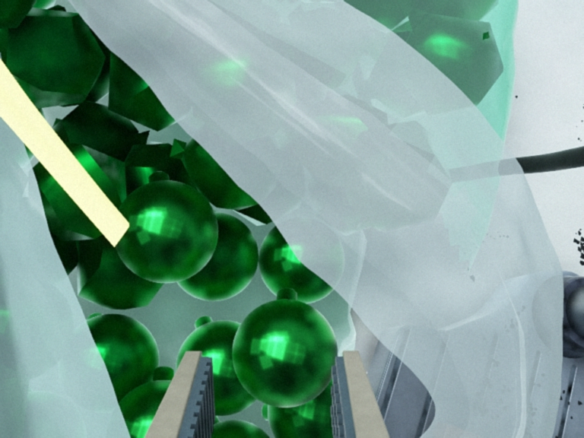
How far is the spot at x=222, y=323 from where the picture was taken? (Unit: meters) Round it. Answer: roughly 0.24 m
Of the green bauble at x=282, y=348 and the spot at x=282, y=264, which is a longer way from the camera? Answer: the spot at x=282, y=264
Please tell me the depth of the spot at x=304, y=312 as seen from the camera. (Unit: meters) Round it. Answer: roughly 0.21 m
